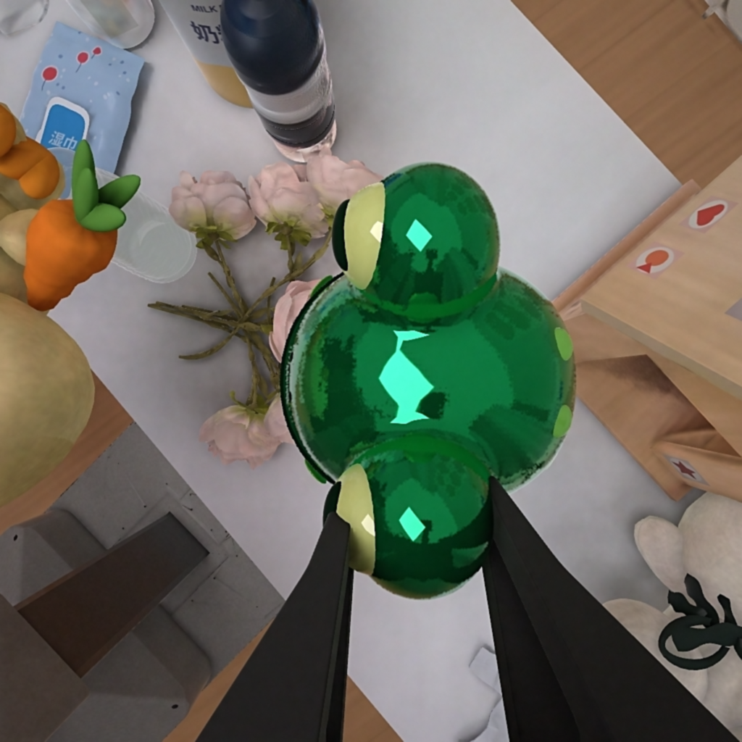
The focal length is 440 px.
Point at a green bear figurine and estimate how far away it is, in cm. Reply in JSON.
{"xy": [439, 383], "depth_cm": 11.4}
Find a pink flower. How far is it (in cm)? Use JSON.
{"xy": [290, 306], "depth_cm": 39.4}
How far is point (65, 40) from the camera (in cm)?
47.4
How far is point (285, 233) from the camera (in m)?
0.425
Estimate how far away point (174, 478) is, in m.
0.925
